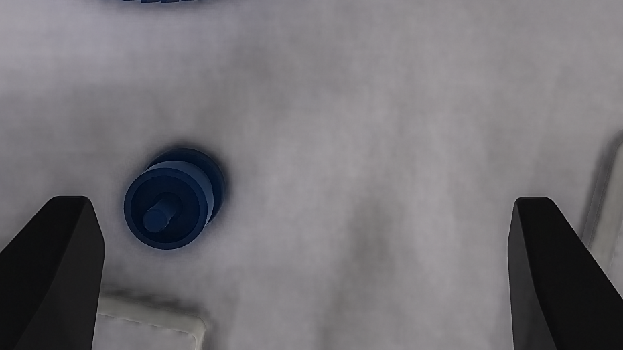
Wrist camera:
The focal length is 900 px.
Give me the width of the blue cylinder, please. Measure in mm.
13mm
What is the depth value of the blue cylinder in mm?
145mm
Estimate the physical length of the blue cylinder from the picture. Measure in mm.
19mm
